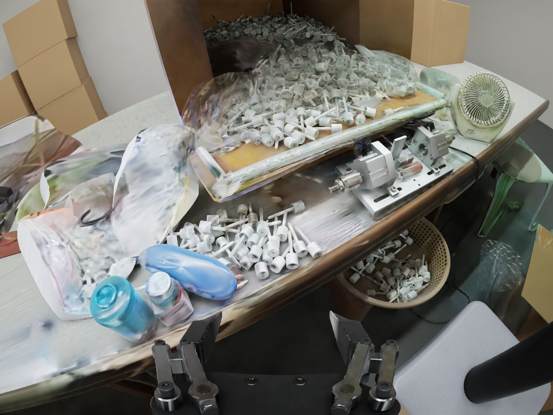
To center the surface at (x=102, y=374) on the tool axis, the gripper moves 28.0 centimeters left and 19.5 centimeters down.
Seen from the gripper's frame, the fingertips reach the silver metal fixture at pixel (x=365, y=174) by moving 16.0 centimeters right, 12.7 centimeters up and 27.8 centimeters forward.
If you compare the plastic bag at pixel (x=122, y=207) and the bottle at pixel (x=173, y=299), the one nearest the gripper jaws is the bottle.
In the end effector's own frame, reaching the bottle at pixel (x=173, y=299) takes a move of 14.4 centimeters left, 5.6 centimeters down and 14.9 centimeters forward.
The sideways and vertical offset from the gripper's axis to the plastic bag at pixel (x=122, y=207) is 30.1 centimeters left and 6.8 centimeters up.
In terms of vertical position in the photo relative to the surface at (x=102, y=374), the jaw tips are further up.
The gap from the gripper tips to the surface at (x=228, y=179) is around 28.0 centimeters.
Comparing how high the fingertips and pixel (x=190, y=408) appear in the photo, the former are higher.
